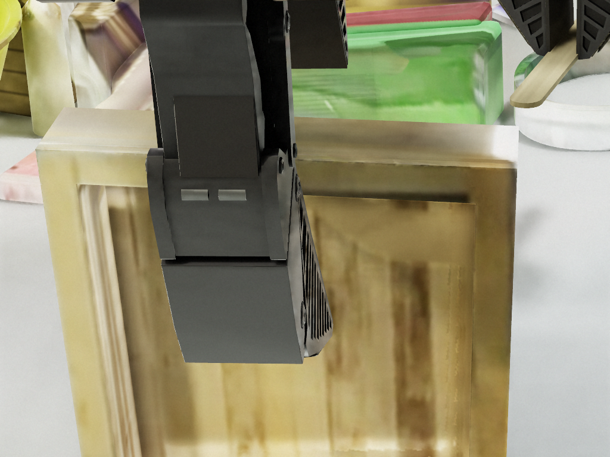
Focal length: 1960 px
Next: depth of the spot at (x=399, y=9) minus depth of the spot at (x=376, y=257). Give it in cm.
27.4
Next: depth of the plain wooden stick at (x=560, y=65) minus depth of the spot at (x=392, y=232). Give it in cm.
9.8
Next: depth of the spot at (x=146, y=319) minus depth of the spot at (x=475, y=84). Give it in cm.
-22.8
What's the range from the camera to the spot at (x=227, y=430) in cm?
52.3
